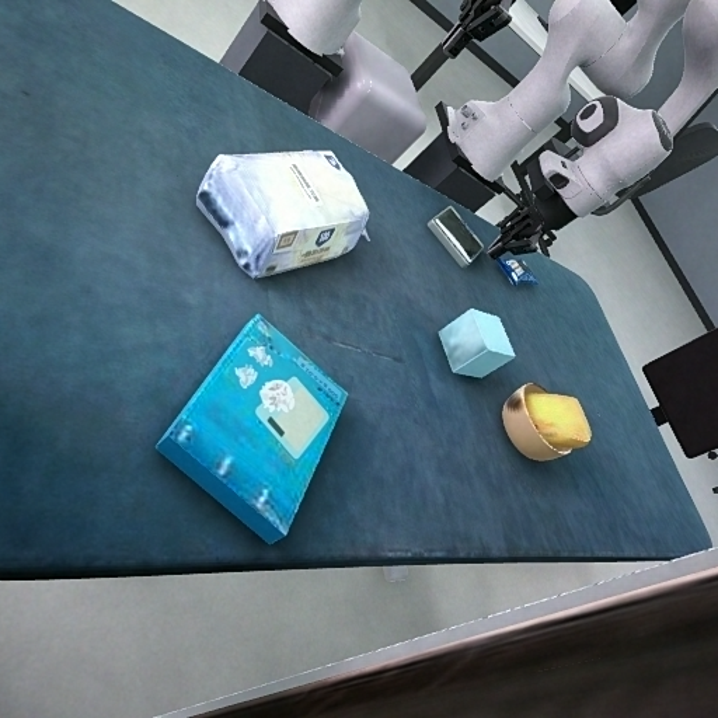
> How far away does the teal blue box @ (x=285, y=400) sit from the point where this was shot (centimeters)?
58.2 cm
> Please report the distance between the lens and the beige bowl @ (x=527, y=443). Answer in centimeters.
85.3 cm
> i need the depth for pixel (x=558, y=676)
Answer in centimeters.
37.2 cm
> What's the range from the camera to pixel (x=675, y=129) (centimeters)?
103.1 cm
